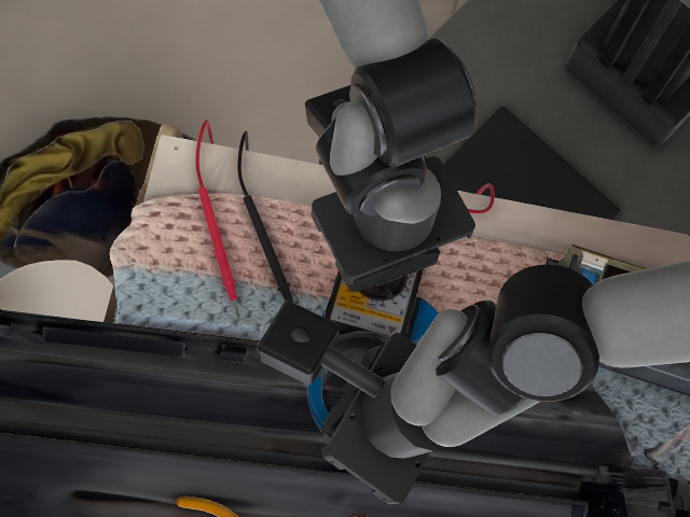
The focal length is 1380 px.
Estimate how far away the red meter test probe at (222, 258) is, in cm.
114.5
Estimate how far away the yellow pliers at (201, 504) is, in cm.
101.8
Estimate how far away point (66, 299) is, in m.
1.216
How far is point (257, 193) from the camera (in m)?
1.129
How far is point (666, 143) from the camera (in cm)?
173.7
